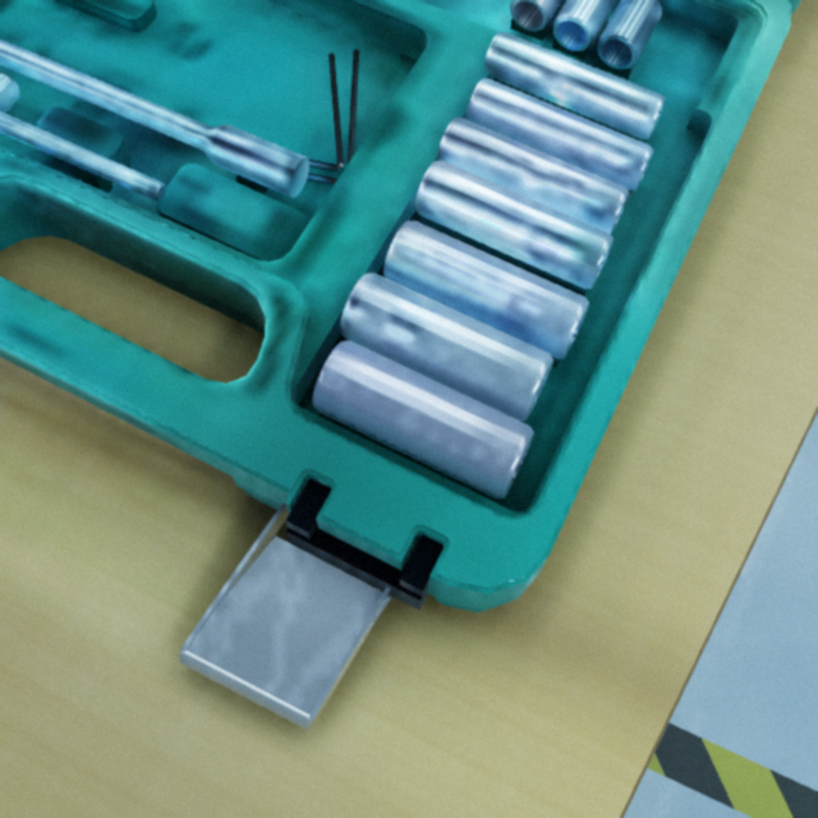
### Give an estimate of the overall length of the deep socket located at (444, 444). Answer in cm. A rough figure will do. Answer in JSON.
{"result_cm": 5}

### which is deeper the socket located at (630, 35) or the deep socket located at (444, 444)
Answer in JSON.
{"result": "socket"}

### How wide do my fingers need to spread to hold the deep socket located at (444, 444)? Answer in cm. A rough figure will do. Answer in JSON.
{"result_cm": 2}

